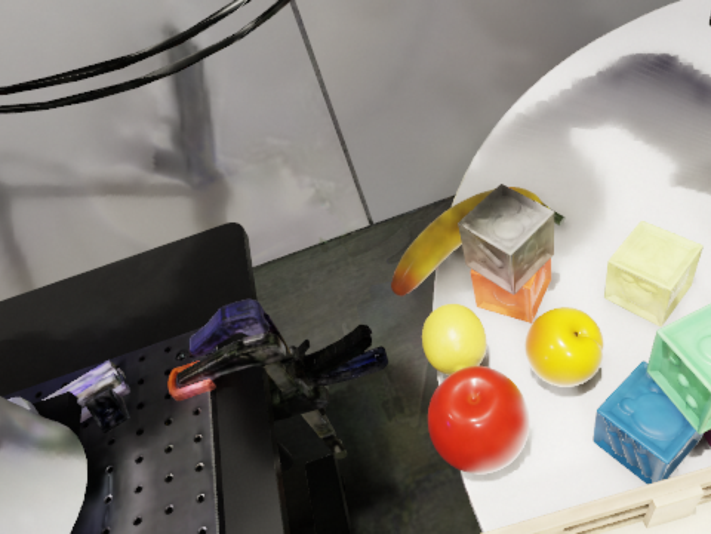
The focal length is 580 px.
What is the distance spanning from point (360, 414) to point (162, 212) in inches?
27.09

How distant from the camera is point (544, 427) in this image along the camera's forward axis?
44.8 cm

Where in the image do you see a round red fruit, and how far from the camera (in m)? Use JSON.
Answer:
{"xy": [483, 427], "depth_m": 0.393}

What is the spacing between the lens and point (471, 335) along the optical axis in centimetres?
46.3

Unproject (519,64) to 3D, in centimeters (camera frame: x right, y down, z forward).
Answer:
(39.6, -48.9, 138.6)

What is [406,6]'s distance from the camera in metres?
1.225

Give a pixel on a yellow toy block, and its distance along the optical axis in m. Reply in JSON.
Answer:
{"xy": [646, 254], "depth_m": 0.460}

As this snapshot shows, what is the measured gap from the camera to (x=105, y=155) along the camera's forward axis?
1.325 meters

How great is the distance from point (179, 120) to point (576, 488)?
1146 millimetres

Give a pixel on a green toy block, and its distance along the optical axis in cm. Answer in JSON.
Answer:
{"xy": [708, 384], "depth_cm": 33.0}

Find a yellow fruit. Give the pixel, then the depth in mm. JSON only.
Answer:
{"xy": [562, 331], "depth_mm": 430}

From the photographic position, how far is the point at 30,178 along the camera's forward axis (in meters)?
1.327

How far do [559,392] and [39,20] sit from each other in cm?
111.7

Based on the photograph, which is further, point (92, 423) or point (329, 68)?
point (329, 68)

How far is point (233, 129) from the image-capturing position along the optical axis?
53.04 inches

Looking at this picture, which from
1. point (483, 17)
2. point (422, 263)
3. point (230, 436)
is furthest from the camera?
point (483, 17)

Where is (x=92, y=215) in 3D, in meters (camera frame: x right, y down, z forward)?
(-0.619, -0.121, 1.432)

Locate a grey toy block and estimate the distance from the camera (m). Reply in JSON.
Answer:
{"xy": [511, 255], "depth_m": 0.428}

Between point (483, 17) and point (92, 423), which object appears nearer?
point (92, 423)

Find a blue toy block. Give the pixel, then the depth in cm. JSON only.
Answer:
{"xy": [636, 420], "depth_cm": 38.1}

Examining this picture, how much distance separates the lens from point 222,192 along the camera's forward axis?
1.465m

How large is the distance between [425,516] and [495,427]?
0.841 m

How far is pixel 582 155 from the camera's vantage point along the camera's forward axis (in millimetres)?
620
